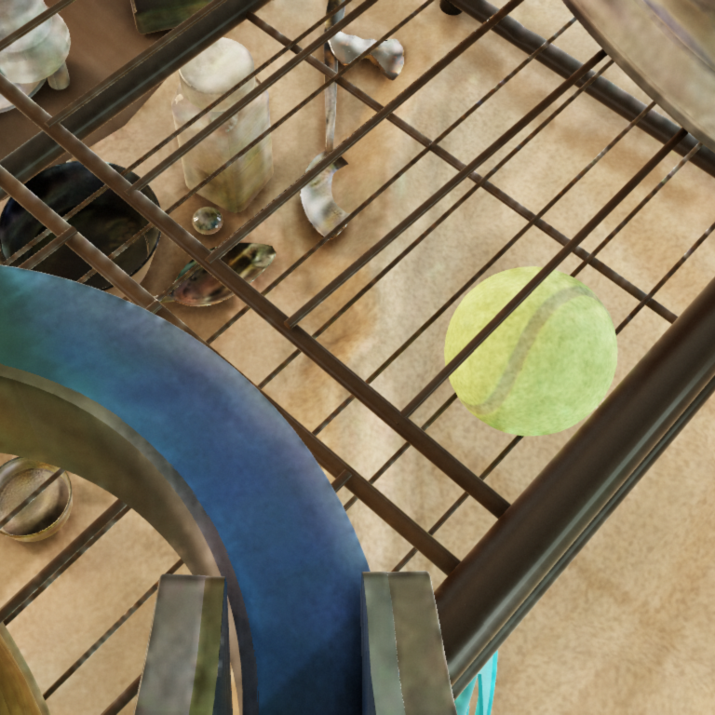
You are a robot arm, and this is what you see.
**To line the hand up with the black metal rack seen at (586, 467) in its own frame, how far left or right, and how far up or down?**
Right 5.9 centimetres, down 3.8 centimetres

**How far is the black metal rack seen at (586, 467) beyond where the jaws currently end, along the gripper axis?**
About 9.2 centimetres

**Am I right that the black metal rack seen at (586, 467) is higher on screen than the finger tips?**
Yes

